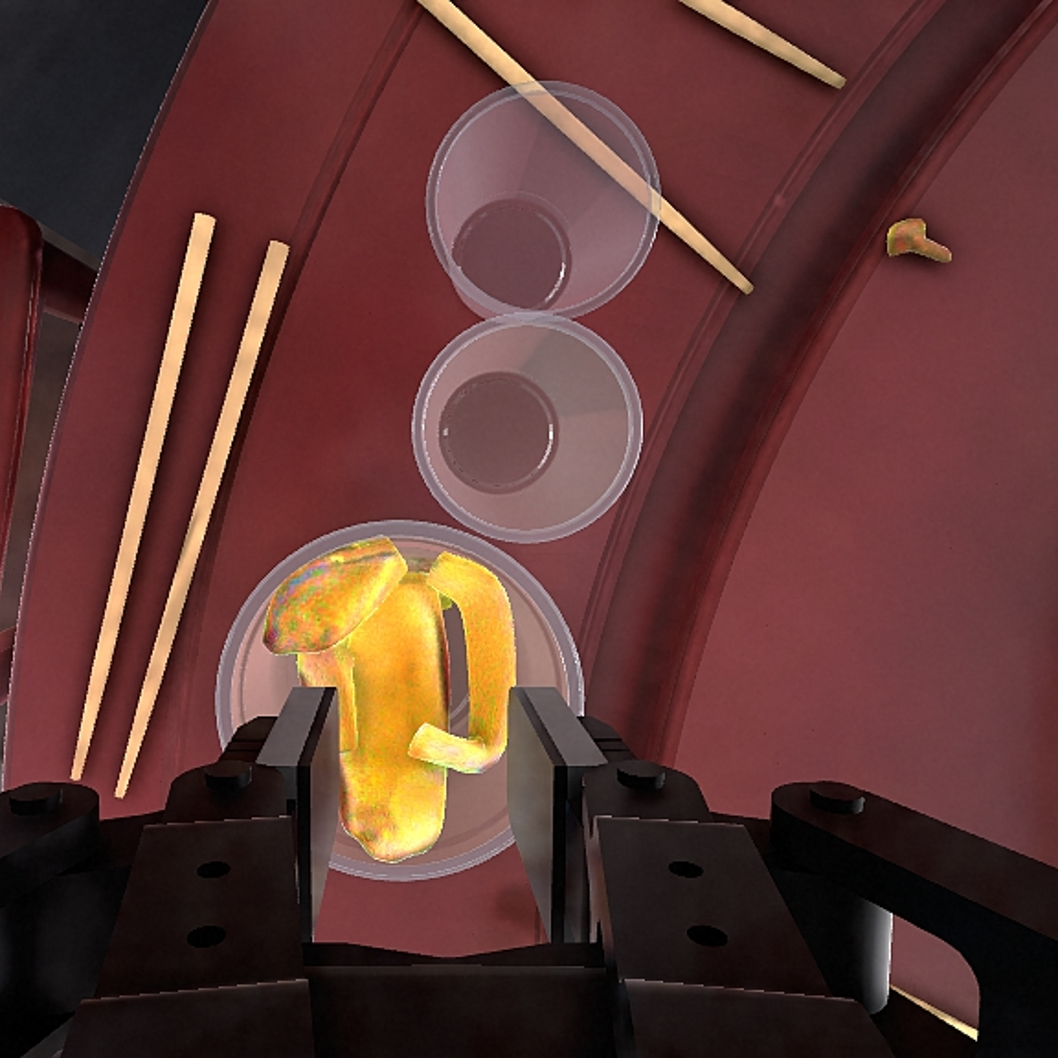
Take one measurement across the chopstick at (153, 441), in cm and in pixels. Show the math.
Physical size ≈ 22.5 cm
Edge pixels: (77, 780), (205, 215)
Size in pixels = √((205 - 77)² + (780 - 215)²) = 579 px
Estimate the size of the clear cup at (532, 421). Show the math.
Physical size ≈ 6.7 cm
Edge pixels: (446, 508), (609, 345)
Size in pixels = √((609 - 446)² + (508 - 345)²) = 231 px
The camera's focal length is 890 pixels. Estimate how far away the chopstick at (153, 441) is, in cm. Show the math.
Distance from the camera = focal length × physical size / size in pixels = 890 × 22.5 / 579 = 34.6 cm
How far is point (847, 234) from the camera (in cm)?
33.8
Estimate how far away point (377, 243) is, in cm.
34.0
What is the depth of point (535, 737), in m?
0.116
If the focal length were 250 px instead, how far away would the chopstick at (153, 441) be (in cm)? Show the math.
Distance from the camera = focal length × physical size / size in pixels = 250 × 22.5 / 579 = 9.7 cm
